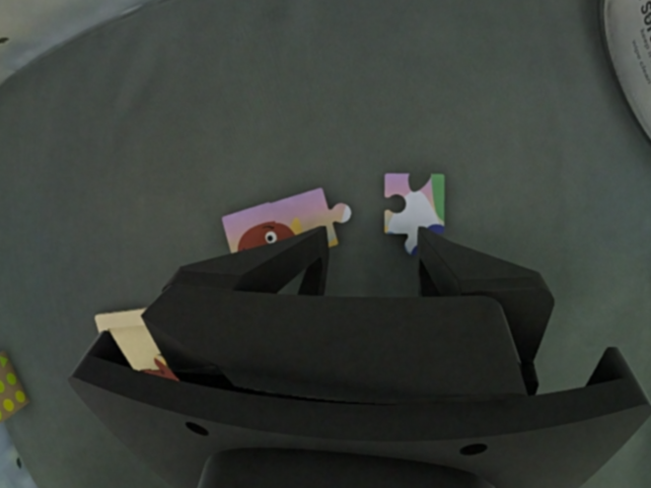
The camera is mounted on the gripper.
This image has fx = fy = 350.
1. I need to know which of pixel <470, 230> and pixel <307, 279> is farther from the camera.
Pixel <470, 230> sits farther back.
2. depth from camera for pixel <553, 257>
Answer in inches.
Around 6.4 in.
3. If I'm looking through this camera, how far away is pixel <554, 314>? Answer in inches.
Its depth is about 6.5 in.
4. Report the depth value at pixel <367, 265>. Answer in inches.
7.1 in, roughly.
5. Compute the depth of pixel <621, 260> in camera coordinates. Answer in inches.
It's about 6.1 in away.
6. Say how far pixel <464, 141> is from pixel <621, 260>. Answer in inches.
approx 4.7 in
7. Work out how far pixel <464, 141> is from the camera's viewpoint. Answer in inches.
That's 6.5 in.
